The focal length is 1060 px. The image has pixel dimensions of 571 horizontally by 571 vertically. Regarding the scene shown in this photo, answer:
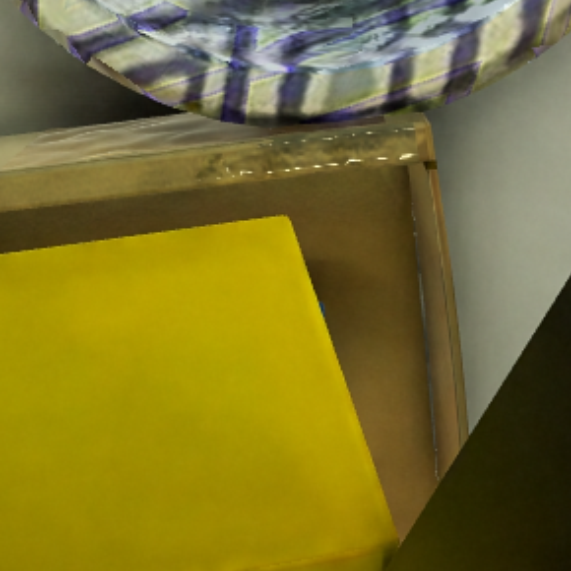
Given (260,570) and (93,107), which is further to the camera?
(93,107)

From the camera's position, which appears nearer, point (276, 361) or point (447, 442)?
point (276, 361)

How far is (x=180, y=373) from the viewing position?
0.07 meters

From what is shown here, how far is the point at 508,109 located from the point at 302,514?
192 mm

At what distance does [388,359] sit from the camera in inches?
10.20

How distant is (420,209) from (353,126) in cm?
3.8

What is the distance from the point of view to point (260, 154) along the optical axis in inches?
7.89

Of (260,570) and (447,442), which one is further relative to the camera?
(447,442)

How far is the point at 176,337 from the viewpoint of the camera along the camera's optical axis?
7.4cm

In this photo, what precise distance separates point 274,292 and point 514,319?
19.0cm

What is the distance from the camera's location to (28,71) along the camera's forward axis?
0.24 m

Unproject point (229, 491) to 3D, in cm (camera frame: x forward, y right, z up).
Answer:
(6.5, -0.3, -1.2)

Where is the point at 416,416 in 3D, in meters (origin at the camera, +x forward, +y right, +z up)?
(0.264, 0.032, -0.032)

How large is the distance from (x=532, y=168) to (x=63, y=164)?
109mm

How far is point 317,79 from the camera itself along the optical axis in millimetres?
200

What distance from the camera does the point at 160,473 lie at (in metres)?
0.07

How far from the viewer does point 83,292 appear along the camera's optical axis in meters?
0.08

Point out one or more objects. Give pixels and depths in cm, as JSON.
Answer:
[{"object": "yellow cube", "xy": [71, 400], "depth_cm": 7.0}]
